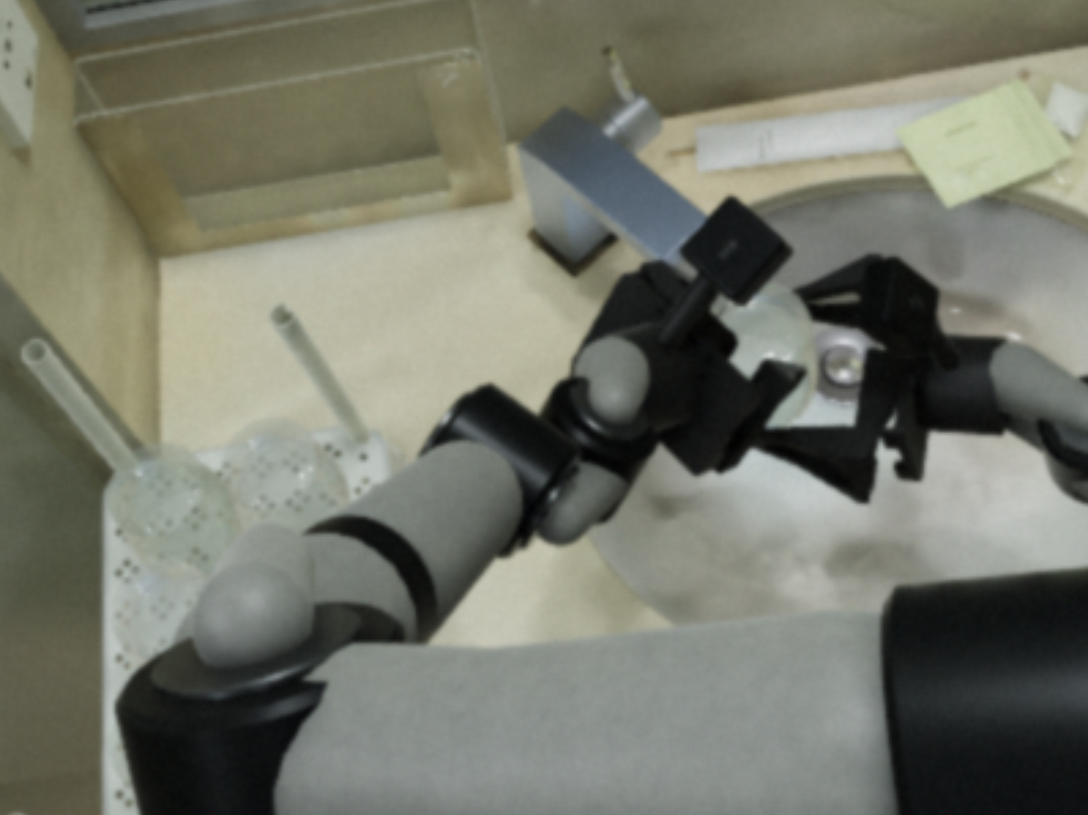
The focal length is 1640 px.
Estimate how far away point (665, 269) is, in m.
0.92
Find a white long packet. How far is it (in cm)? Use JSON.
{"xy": [753, 140], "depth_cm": 119.6}
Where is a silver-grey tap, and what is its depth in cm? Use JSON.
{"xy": [602, 209], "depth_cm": 104.3}
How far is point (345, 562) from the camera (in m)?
0.58
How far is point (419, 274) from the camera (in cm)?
118.8
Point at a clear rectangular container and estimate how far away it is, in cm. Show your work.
Position in the image: (345, 97)
Opposite edges: (98, 163), (494, 93)
Size in the image = sqrt((494 - 98)^2 + (163 - 93)^2) = 402 px
Physical size: about 27.3 cm
Depth = focal length * physical size / size in the image = 1640 * 27.3 / 402 = 111.4 cm
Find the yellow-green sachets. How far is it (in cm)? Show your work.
Position in the image: (990, 121)
Opposite edges: (919, 169), (1030, 125)
Size in the image = sqrt((1030 - 919)^2 + (169 - 125)^2) = 119 px
Physical size: about 8.5 cm
Depth = focal length * physical size / size in the image = 1640 * 8.5 / 119 = 117.1 cm
